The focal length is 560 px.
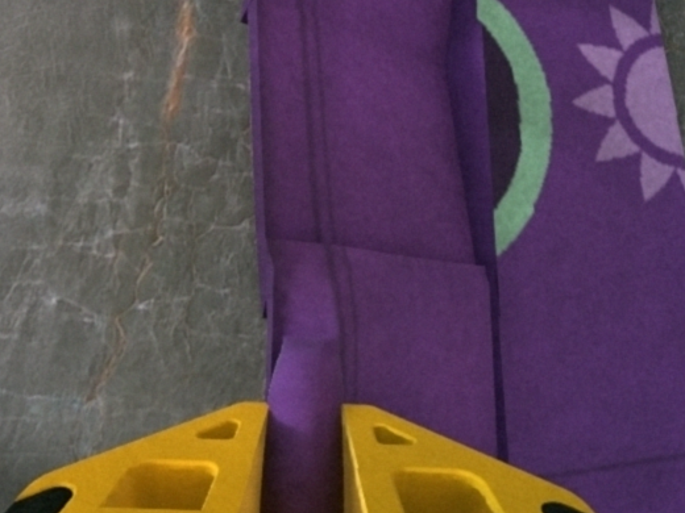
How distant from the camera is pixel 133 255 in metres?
0.205

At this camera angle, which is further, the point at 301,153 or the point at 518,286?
the point at 518,286

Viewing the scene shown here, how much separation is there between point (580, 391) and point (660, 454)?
1.56 inches

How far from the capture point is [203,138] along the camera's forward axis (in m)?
0.215

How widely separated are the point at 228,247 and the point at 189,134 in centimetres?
4.8

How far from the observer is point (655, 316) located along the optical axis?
24.0 centimetres

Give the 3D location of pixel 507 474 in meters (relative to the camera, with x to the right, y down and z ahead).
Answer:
(0.020, 0.027, 0.074)

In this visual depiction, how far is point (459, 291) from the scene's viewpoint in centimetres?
14.4

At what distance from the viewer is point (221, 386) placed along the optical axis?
0.208 metres

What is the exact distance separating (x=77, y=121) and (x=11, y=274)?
0.204 ft

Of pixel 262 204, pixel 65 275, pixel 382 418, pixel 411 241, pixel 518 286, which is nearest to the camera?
pixel 382 418

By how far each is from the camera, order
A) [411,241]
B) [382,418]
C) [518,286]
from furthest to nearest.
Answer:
[518,286]
[411,241]
[382,418]

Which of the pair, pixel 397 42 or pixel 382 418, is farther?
pixel 397 42

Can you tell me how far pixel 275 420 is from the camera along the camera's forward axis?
86 mm

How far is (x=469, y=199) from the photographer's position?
0.161 meters

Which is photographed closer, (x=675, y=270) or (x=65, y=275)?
(x=65, y=275)

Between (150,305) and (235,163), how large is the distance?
6.4cm

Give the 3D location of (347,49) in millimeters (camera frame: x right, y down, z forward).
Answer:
(1, -55, 144)

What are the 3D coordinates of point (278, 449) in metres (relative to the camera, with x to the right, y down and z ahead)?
(-0.010, 0.028, 0.084)

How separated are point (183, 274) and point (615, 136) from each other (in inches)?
7.46

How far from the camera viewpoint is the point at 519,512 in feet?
0.217

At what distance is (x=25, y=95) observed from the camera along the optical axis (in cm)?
20.2

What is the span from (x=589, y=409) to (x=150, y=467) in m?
0.199
